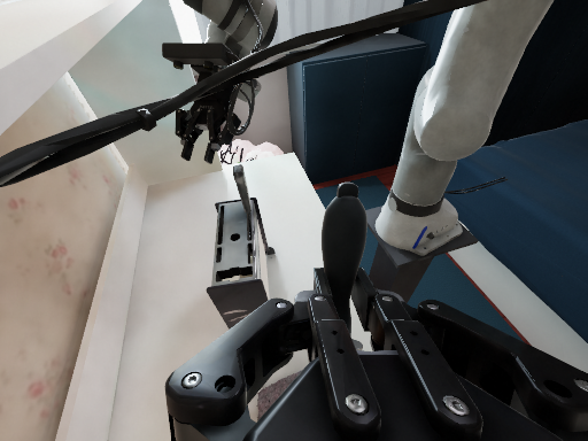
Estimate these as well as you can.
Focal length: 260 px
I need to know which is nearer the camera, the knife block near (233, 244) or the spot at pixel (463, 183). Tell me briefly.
The knife block near (233, 244) is closer.

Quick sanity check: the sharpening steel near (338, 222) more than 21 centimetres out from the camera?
nope

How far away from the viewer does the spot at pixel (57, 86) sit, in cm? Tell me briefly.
Approximately 63.6 centimetres.

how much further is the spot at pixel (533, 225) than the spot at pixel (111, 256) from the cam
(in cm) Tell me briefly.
Depth difference is 42.3 centimetres.

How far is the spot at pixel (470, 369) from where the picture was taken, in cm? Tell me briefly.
About 10.0 centimetres.

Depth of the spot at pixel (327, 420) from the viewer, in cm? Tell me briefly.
Somewhere near 6.7 centimetres.

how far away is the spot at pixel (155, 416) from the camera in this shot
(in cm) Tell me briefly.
Approximately 46.0 centimetres.

